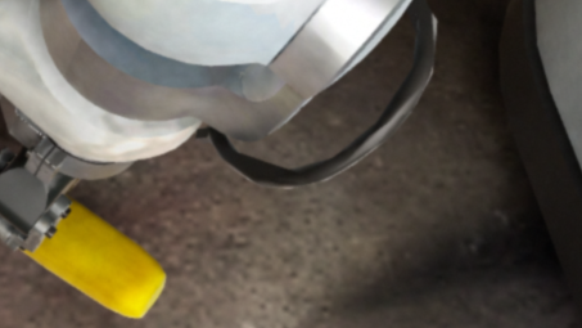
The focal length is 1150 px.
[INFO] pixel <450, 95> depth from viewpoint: 71.2 centimeters
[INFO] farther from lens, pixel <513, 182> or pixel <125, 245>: Pixel <513, 182>
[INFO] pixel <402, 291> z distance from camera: 64.1 centimeters
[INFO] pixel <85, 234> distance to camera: 55.6 centimeters
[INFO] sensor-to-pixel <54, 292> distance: 60.5 centimeters
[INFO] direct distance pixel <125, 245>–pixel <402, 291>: 16.5 centimeters
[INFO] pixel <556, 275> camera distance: 66.2 centimeters
